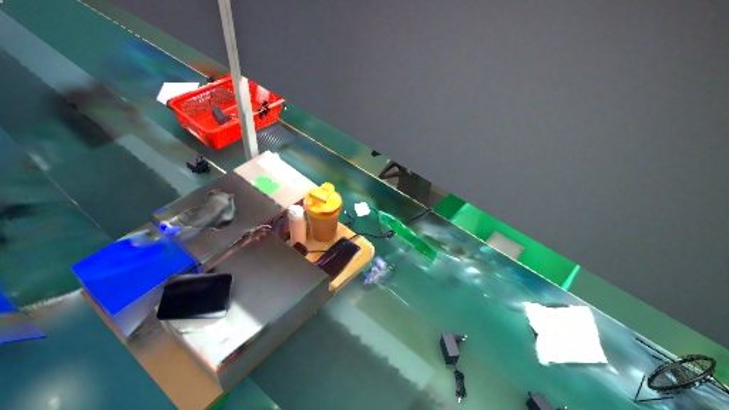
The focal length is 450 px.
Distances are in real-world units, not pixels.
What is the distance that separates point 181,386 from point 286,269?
320 mm

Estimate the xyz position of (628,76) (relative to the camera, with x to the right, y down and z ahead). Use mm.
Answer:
(325, -159, 552)

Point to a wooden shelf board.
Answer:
(190, 389)

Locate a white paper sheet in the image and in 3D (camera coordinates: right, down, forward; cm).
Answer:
(575,343), at (53.1, 34.9, 112.7)

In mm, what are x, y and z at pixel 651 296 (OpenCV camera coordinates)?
(440, 141, 688)

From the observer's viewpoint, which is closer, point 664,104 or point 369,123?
point 664,104

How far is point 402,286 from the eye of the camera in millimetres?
1229

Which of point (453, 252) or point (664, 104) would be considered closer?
point (664, 104)

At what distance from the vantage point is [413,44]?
738mm

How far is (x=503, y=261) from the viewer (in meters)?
1.314

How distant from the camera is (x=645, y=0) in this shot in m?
0.502

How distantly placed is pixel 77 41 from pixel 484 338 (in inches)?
88.00

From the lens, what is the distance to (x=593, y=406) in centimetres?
102.3

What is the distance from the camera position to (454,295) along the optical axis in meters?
1.219

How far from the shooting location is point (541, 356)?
1102 millimetres

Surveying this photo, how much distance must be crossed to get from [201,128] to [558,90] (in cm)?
121.5

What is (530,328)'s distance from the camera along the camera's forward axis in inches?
45.64

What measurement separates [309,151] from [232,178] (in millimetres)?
451

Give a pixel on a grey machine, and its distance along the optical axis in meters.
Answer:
[235,342], 0.901 meters
